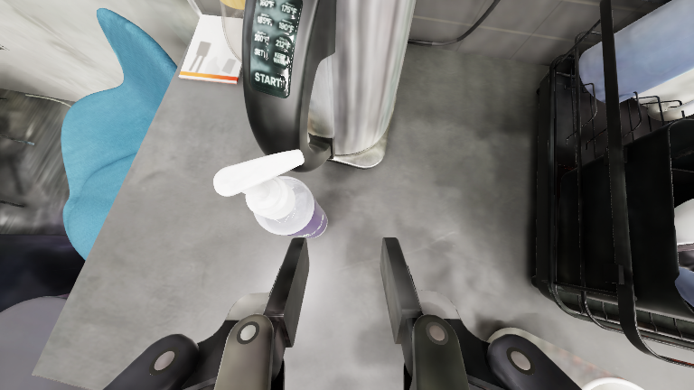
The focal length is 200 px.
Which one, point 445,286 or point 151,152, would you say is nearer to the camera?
point 445,286

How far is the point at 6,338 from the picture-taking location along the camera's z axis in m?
0.655

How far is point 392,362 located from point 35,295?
148.2 centimetres

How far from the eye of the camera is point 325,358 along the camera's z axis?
0.845 ft

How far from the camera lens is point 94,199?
2.564 feet

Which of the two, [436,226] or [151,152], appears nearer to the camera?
[436,226]

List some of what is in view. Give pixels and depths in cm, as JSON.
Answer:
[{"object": "purple bottle", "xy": [307, 219], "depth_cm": 15.8}, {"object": "black dish rack", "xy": [622, 251], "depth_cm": 17.3}]

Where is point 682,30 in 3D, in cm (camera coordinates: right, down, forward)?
(34.7, -17.0, 20.8)

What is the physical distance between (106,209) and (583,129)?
4.486 feet

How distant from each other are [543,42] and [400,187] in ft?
1.113

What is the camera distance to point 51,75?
1058mm

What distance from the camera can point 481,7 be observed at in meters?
0.302

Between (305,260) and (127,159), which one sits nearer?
(305,260)

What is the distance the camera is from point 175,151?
322 millimetres

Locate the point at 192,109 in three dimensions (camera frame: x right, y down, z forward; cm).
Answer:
(-26.1, -14.4, 34.0)

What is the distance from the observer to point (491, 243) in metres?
0.292

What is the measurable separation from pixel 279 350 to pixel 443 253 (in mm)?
277

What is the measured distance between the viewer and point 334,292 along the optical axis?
0.275m
